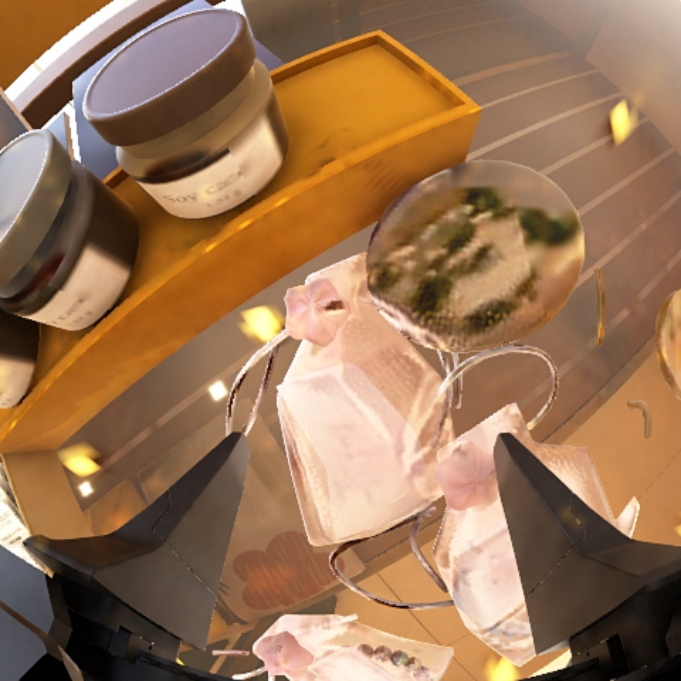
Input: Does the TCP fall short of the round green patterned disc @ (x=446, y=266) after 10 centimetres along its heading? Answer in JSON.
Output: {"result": false}
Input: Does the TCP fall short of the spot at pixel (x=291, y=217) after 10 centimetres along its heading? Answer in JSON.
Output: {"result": false}
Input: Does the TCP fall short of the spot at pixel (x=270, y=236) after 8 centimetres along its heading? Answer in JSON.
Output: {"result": false}
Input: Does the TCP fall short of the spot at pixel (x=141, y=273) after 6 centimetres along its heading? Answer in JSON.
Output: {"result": false}
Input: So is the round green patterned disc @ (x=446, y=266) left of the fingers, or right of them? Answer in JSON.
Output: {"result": "right"}
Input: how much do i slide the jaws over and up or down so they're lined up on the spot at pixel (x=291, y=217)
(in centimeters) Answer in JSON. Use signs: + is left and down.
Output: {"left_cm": 3.0, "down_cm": -6.6}
